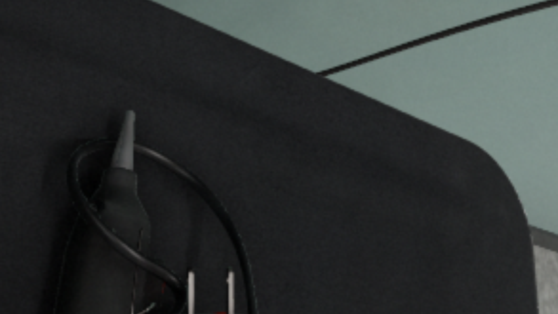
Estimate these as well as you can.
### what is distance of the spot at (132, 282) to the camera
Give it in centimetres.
22.1

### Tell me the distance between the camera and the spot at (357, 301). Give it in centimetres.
33.0

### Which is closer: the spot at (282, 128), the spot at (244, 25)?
spot at (282, 128)

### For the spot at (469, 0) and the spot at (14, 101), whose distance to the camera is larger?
spot at (469, 0)

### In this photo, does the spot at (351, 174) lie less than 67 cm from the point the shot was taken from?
Yep.

